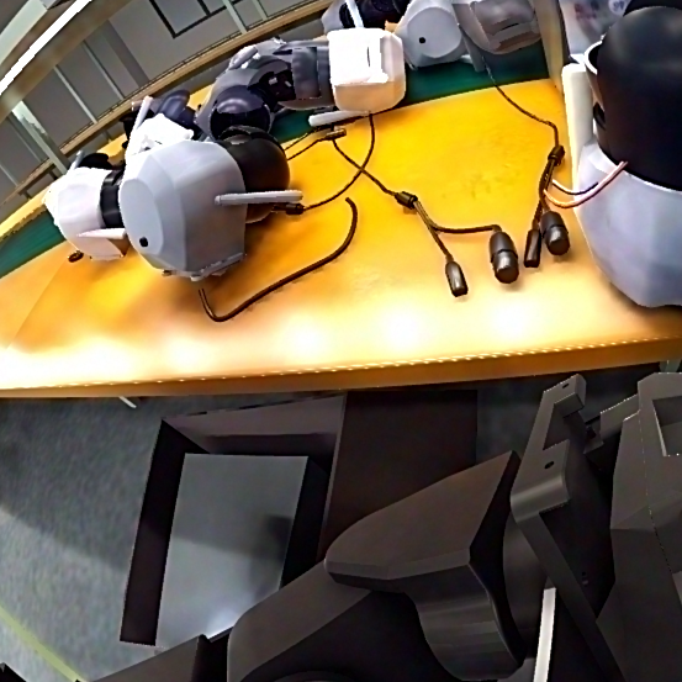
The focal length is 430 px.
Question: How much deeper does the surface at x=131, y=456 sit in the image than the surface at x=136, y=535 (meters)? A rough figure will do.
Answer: The surface at x=131, y=456 is 0.77 metres farther back.

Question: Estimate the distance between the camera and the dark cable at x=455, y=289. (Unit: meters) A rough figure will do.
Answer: It's about 0.29 metres away.

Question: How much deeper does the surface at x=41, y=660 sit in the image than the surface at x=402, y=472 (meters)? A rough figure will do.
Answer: Roughly 0.42 metres farther from the camera.

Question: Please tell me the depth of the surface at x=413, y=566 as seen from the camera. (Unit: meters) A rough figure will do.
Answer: Its depth is about 0.11 metres.

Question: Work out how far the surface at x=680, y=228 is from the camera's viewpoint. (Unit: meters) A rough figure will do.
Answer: Maybe 0.16 metres.

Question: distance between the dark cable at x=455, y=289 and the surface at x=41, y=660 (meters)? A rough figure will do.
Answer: It's about 1.78 metres.

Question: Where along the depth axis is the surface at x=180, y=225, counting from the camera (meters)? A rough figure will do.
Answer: Roughly 0.35 metres.

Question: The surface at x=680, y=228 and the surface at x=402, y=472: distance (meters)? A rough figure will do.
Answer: Just about 0.45 metres.

